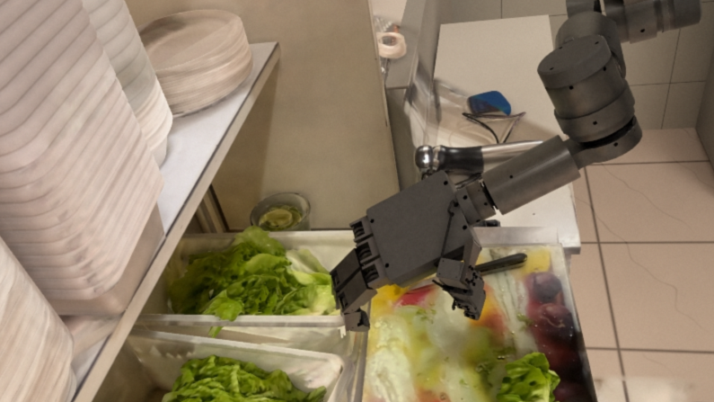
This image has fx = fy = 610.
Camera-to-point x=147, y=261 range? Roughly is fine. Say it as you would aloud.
fifty-four centimetres
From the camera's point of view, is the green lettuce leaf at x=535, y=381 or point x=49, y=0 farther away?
the green lettuce leaf at x=535, y=381
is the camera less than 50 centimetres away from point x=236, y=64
nope
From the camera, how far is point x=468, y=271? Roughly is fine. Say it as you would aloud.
sixty-one centimetres
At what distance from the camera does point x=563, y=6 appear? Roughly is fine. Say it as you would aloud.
two hundred thirty-seven centimetres
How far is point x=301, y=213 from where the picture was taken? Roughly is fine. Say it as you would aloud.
one hundred nine centimetres
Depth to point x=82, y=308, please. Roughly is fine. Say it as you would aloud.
fifty centimetres
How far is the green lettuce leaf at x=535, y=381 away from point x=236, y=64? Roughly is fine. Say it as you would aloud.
fifty-three centimetres
